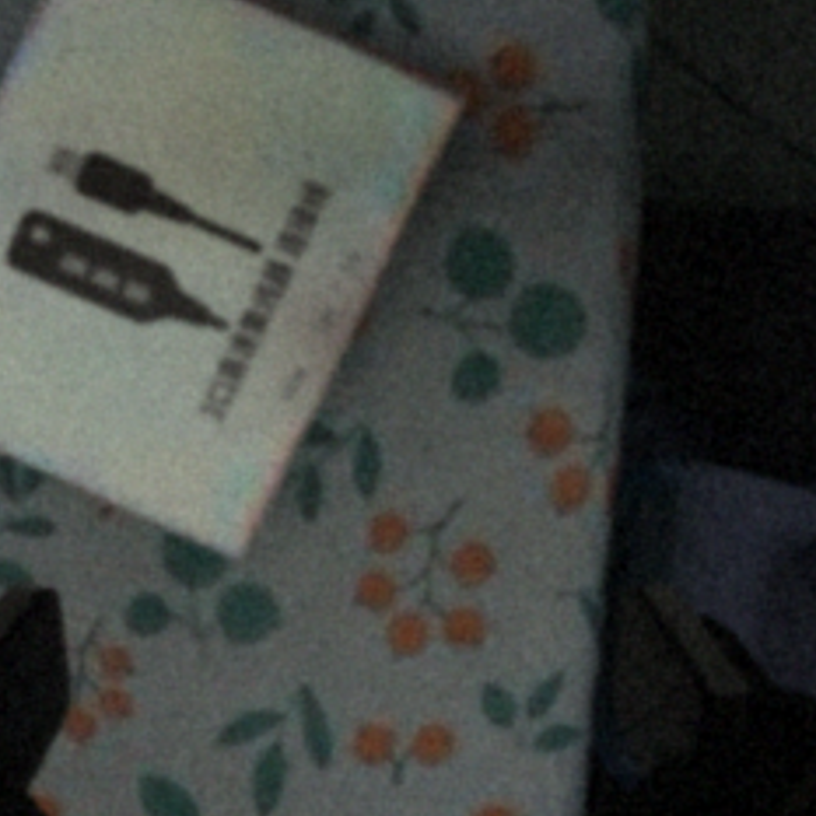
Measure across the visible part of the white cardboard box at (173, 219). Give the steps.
Actual span ~ 20.6 cm
Edge pixels: (53, 479), (276, 0)
Apparent span = sqrt((276 - 53)**2 + (479 - 0)**2) = 528 px
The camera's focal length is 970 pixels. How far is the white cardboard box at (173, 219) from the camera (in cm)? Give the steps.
Distance = focal length * actual span / apparent span = 970 * 20.6 / 528 = 37.8 cm
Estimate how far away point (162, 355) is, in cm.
36.8
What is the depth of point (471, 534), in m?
0.436
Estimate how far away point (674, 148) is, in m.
1.102
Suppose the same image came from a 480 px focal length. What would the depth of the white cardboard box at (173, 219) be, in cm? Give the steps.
Distance = focal length * actual span / apparent span = 480 * 20.6 / 528 = 18.7 cm
